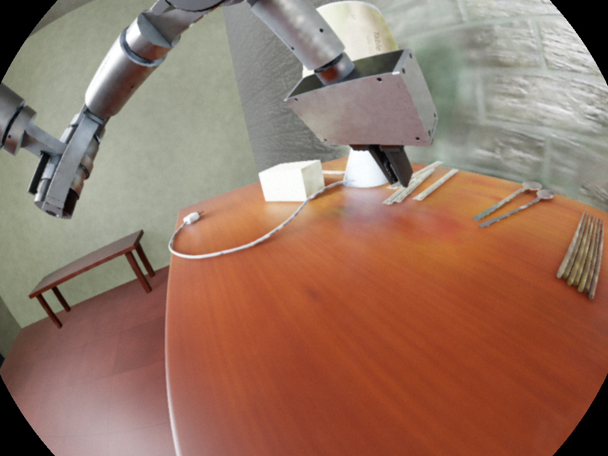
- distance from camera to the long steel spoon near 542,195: 24.2 cm
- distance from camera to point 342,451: 7.4 cm
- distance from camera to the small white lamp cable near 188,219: 43.4 cm
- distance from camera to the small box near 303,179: 39.5 cm
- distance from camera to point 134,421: 59.3 cm
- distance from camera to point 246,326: 16.9 cm
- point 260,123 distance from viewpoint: 158.4 cm
